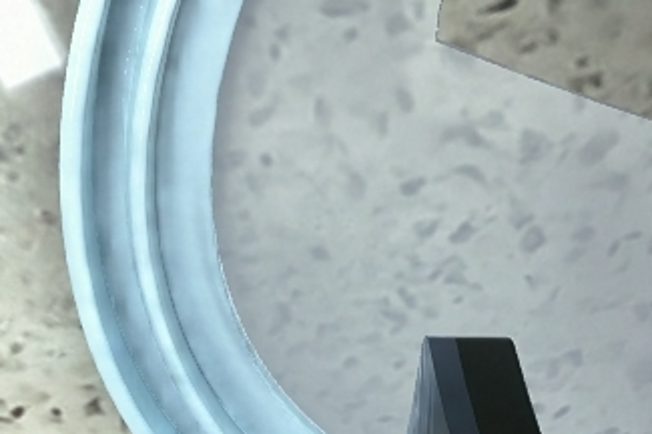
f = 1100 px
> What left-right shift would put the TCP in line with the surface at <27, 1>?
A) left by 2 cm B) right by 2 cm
A
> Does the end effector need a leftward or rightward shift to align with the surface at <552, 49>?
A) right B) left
A
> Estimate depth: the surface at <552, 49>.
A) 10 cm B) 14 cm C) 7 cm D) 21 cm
B
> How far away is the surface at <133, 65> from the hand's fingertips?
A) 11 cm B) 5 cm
B
